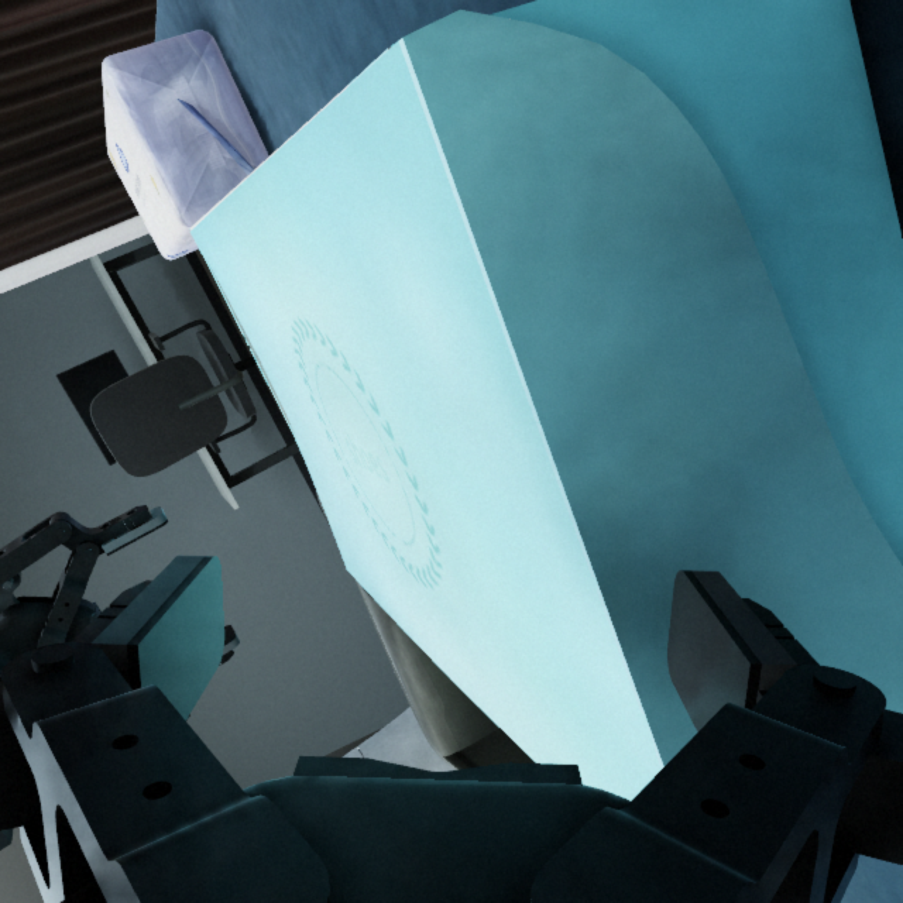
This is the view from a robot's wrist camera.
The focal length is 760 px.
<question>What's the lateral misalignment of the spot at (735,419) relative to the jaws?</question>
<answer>I'd say 0.057 meters to the right.</answer>
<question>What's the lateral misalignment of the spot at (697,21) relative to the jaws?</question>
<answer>I'd say 0.047 meters to the right.</answer>
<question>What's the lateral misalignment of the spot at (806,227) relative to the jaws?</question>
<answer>I'd say 0.076 meters to the right.</answer>
